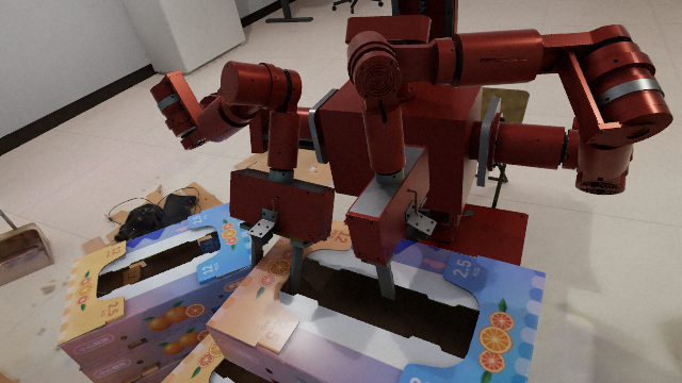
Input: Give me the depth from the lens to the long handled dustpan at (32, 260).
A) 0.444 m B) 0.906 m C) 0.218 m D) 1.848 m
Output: D)
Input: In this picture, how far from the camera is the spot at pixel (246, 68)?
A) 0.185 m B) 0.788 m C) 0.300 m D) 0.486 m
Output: D)
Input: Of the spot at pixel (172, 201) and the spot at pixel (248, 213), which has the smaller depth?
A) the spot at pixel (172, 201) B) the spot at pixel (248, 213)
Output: B)
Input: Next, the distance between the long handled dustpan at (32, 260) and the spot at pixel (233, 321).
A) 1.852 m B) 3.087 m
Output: A)
